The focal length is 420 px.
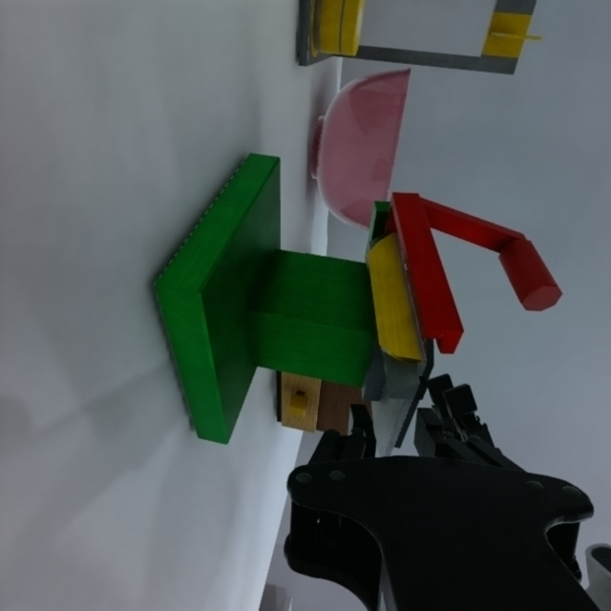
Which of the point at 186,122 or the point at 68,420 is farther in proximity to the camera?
the point at 186,122

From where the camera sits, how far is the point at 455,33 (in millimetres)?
455

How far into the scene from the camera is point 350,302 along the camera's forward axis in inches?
7.78

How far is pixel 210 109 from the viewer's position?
15.9 centimetres

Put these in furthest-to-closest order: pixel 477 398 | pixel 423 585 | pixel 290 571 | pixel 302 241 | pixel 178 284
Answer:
pixel 290 571 > pixel 477 398 > pixel 302 241 > pixel 178 284 > pixel 423 585

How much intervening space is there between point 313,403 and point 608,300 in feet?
1.663

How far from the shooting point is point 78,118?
0.093 metres

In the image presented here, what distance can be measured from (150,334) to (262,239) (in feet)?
0.240

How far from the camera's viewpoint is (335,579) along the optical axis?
0.118 meters

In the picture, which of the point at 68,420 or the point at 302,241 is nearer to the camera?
the point at 68,420

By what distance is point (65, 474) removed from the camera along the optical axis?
111 mm

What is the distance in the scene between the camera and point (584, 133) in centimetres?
49.1

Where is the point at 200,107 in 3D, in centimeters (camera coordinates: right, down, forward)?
(-3.7, -7.1, 15.1)

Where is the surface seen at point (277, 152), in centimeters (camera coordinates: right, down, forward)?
(-1.8, -9.7, 26.6)

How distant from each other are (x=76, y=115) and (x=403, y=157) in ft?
1.700

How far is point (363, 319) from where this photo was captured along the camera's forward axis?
19.0 cm

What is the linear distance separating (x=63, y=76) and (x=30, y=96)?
0.011m

